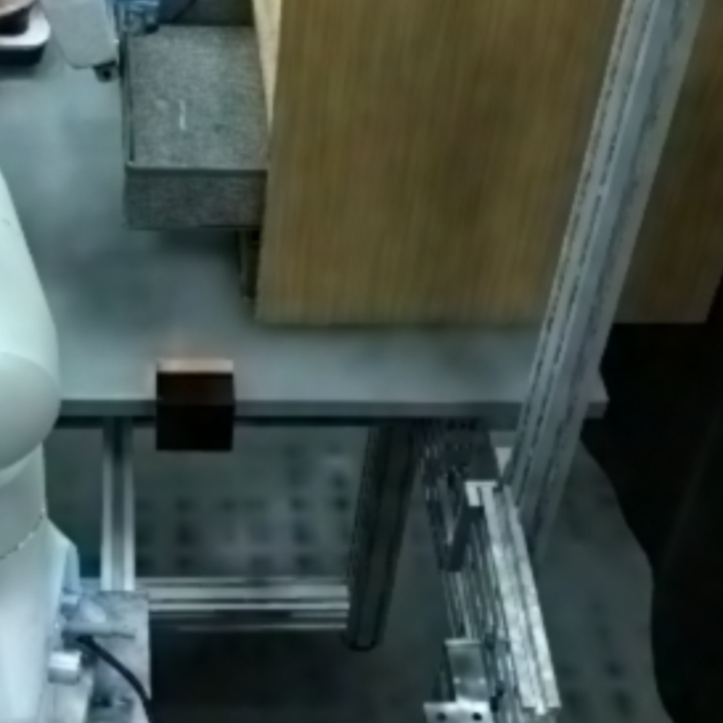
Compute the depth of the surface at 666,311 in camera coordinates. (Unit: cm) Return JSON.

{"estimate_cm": 126.1}

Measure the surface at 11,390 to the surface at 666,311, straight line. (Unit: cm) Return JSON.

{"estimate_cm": 64.7}

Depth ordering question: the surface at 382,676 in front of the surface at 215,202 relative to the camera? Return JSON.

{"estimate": false}

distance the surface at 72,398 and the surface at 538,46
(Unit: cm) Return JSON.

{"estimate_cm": 42.2}

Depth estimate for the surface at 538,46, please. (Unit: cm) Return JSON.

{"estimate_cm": 106.3}

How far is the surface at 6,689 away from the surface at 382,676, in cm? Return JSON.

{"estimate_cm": 110.3}

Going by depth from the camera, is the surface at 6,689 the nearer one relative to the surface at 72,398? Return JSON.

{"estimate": true}

